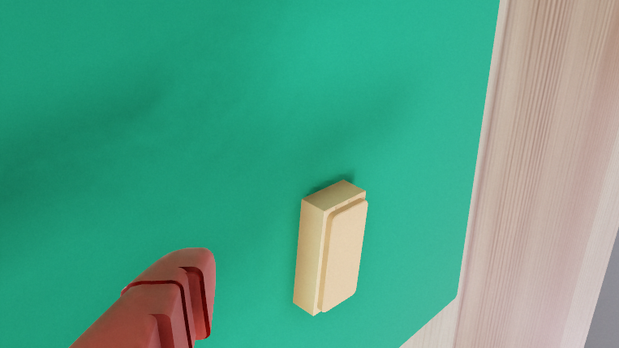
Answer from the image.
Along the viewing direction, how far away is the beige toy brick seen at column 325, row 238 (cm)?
17.8 cm.
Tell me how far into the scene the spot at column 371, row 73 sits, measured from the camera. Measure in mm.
180 mm.
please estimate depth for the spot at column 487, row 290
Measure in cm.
32.8 cm.
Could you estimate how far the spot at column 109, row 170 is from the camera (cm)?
13.1 cm.
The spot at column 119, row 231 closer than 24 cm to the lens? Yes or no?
Yes.
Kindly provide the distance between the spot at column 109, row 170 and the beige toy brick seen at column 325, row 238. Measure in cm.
6.4 cm.
